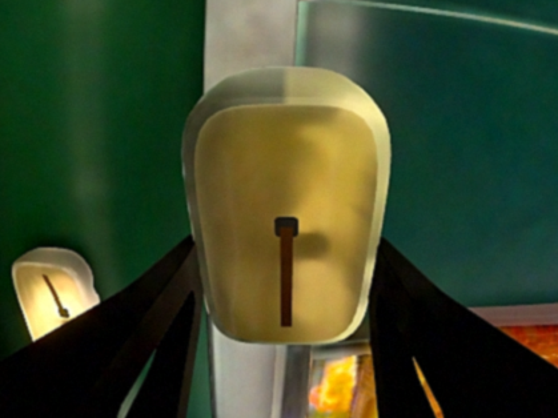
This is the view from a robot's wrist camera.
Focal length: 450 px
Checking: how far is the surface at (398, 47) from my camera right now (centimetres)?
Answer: It's 17.5 cm away.
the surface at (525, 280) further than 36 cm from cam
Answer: no
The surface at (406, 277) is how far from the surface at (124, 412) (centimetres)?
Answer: Roughly 26.7 cm in a straight line.
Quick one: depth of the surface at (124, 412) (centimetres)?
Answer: Close to 27.9 cm.
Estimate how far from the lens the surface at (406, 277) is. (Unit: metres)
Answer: Approximately 0.086 m.
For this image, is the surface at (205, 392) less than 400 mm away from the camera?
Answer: yes
